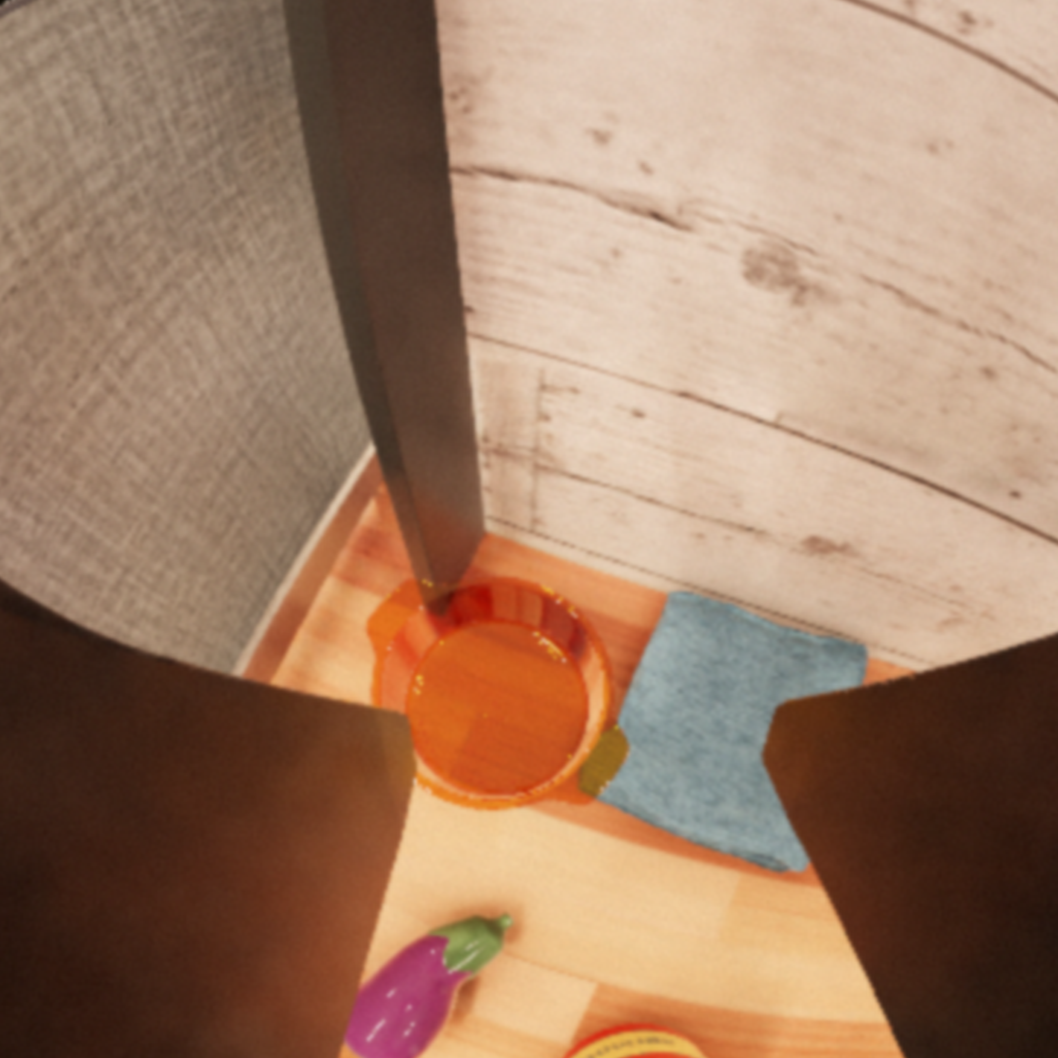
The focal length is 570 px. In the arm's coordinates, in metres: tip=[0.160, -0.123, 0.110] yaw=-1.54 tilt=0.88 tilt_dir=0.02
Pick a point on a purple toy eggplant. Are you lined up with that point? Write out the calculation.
Purple toy eggplant: at (424, 998)
Going straight down, the gripper lands at: (558, 781)
Gap right in the image ≈ -0.045 m
Gap up in the image ≈ -0.081 m
Image right, in the arm's axes = (cos(yaw), sin(yaw)) = (cos(-1.54), sin(-1.54)) = (0.031, -1.000)
Image up, in the arm's axes = (-sin(yaw), cos(yaw)) = (1.000, 0.031)
Move = gap right · image right + gap up · image up = -0.045 · (0.031, -1.000) + (-0.081) · (1.000, 0.031) = (-0.082, 0.042) m
Goal = tip + move = (0.160, -0.123) + (-0.082, 0.042) = (0.078, -0.081) m
Length of the move = √((-0.082)² + 0.042²) = 0.092 m
Lined up (within 0.02 m)? 0.092 ≥ 0.02, so no
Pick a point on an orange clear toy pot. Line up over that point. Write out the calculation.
Orange clear toy pot: at (502, 660)
Going straight down, the gripper lands at: (558, 781)
Gap right in the image ≈ -0.019 m
Gap up in the image ≈ 0.052 m
Image right, in the arm's axes = (cos(yaw), sin(yaw)) = (cos(-1.54), sin(-1.54)) = (0.031, -1.000)
Image up, in the arm's axes = (-sin(yaw), cos(yaw)) = (1.000, 0.031)
Move = gap right · image right + gap up · image up = -0.019 · (0.031, -1.000) + 0.052 · (1.000, 0.031) = (0.051, 0.021) m
Goal = tip + move = (0.160, -0.123) + (0.051, 0.021) = (0.211, -0.102) m
Length of the move = √(0.051² + 0.021²) = 0.055 m
Already lined up (within 0.02 m)? 0.055 ≥ 0.02, so no
